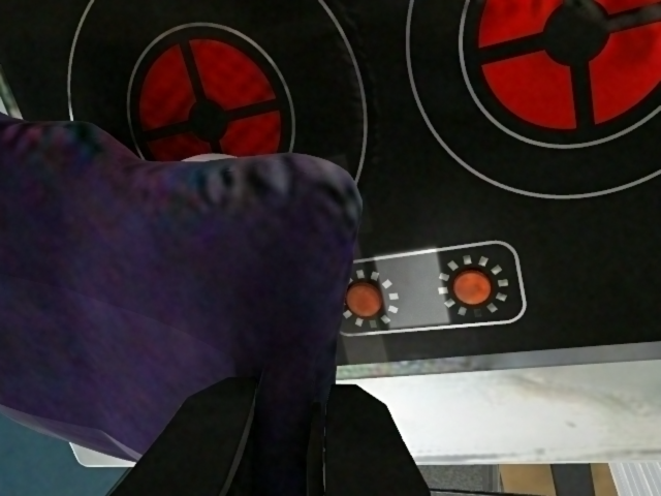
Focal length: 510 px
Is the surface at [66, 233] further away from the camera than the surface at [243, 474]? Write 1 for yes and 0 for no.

1

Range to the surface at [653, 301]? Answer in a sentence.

It's roughly 15.5 centimeters from the lens.

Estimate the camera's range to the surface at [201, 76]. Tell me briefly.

Looks like 16.7 centimeters.

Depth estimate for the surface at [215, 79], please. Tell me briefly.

16.6 centimeters, roughly.

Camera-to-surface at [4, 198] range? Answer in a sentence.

The surface at [4, 198] sits about 11.6 centimeters away.

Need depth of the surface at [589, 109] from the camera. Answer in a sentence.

The surface at [589, 109] sits about 14.2 centimeters away.

